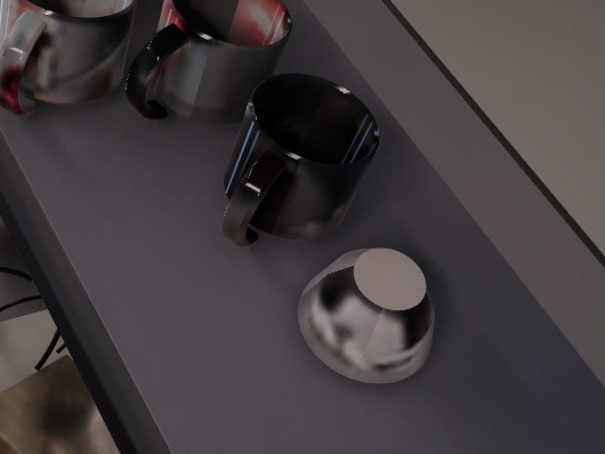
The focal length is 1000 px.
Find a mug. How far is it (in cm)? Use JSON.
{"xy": [301, 120], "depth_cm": 64.7}
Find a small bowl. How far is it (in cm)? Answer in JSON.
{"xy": [384, 308], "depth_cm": 56.0}
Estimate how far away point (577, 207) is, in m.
0.275
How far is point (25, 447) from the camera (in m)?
1.111
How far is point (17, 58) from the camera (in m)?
0.575
